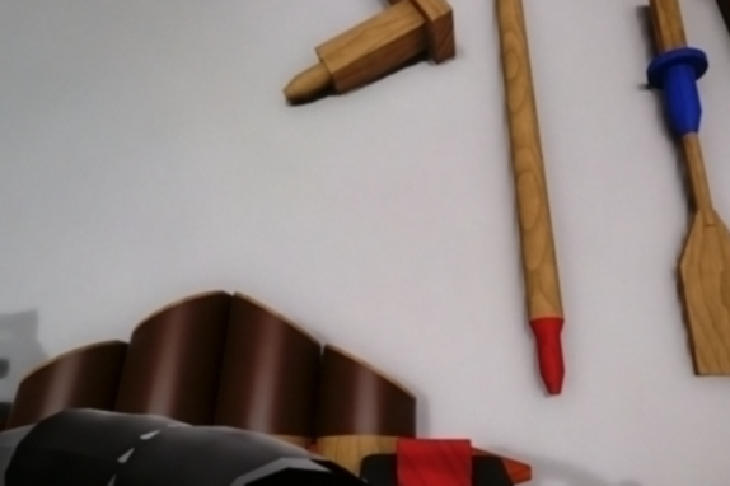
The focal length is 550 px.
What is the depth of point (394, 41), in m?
0.23
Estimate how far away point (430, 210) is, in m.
0.21
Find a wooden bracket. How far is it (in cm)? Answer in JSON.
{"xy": [403, 24], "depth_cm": 22.8}
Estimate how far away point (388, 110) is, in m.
0.24
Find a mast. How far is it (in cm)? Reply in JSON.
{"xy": [516, 64], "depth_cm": 23.0}
